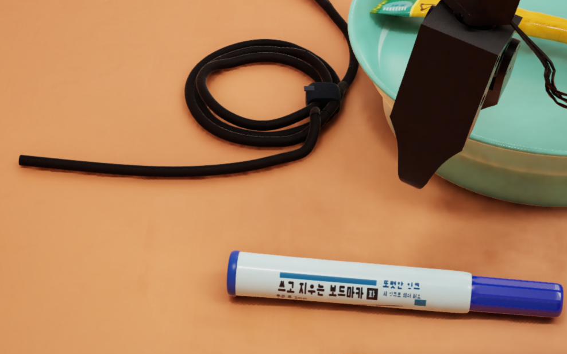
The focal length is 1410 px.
[request] Seen from the camera, which is farther off, the coiled black cable seen at (257, 51) or the blue-capped white marker seen at (455, 287)?
(A) the coiled black cable
(B) the blue-capped white marker
[reply] (A)
[request] Is the surface at (392, 89) at a shallower depth than the surface at (416, 347)?
(A) Yes
(B) No
[reply] (B)
[request] At what distance from the camera does the surface at (315, 273) appear?
(A) 85.9 cm
(B) 56.2 cm
[reply] (B)
